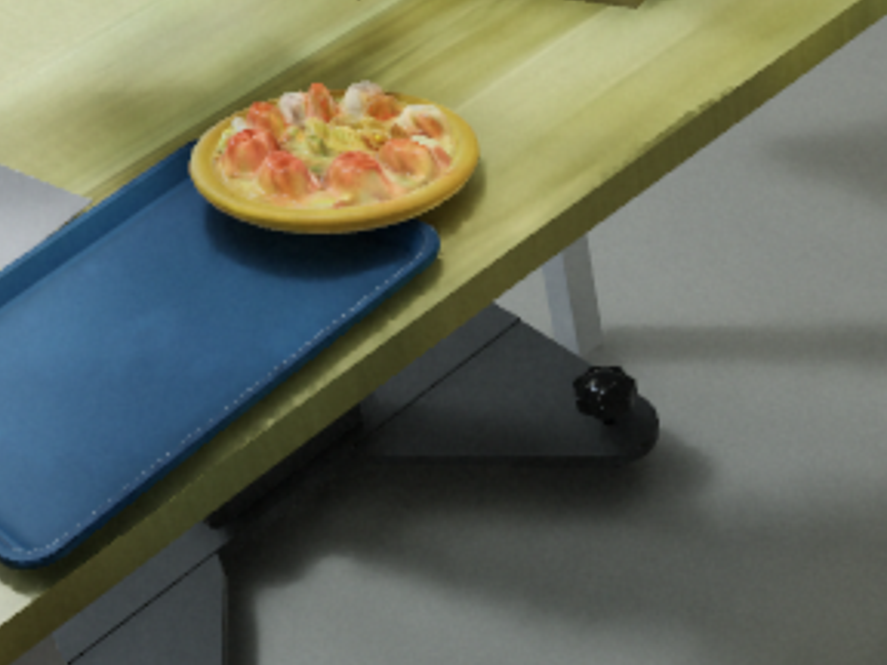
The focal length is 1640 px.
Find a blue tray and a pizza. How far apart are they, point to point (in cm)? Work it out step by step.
Blue tray: at (140, 303), depth ≈ 93.7 cm
Pizza: at (251, 161), depth ≈ 94.8 cm
Offset across the image ≈ 10.3 cm
Depth offset = 94.8 - 93.7 = 1.1 cm
Straight-line distance = √(offset across the image² + depth offset²) = √(10.3² + 1.1²) = 10.4 cm
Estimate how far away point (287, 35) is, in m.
1.153
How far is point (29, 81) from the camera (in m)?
1.194
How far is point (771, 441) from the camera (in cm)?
170.7
